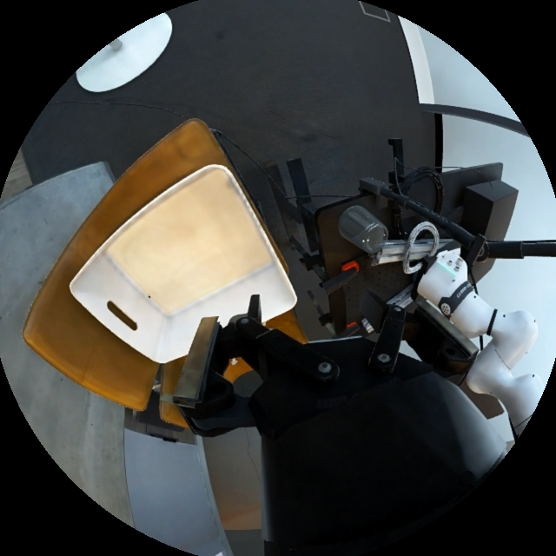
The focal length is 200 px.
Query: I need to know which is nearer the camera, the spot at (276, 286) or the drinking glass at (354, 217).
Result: The drinking glass at (354, 217).
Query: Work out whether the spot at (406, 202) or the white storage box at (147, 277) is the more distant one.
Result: The white storage box at (147, 277).
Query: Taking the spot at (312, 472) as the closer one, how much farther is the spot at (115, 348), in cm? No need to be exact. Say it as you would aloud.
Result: Thirty-two centimetres.
